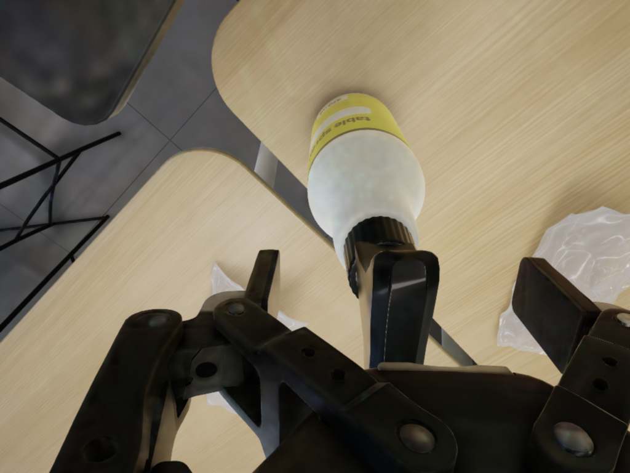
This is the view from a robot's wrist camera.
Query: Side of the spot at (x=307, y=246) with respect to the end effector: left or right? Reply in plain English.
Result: In this image, the spot at (x=307, y=246) sits on the gripper's left.
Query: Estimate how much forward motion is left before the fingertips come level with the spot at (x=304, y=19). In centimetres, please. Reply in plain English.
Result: The spot at (x=304, y=19) lies ahead of the gripper tips, along the gripper axis, by 20.0 centimetres.
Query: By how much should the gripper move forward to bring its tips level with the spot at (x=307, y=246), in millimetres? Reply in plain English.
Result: The fingertips would draw even with the spot at (x=307, y=246) after a forward move of 219 millimetres.
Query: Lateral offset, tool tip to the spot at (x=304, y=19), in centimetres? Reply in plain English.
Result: The off-center distance of the spot at (x=304, y=19) from the gripper centerline is 4.0 centimetres to the left.
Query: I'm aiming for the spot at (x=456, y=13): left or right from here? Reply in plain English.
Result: The side of the gripper that the spot at (x=456, y=13) is on is the right.
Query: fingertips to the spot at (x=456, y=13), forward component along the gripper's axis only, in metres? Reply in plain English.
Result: The remaining forward travel before the fingers are even with the spot at (x=456, y=13) is 0.200 metres.
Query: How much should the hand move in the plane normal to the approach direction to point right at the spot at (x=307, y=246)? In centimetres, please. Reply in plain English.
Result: The in-plane displacement from the gripper axis to the spot at (x=307, y=246) amounts to 3.9 centimetres to the left and 9.3 centimetres down.
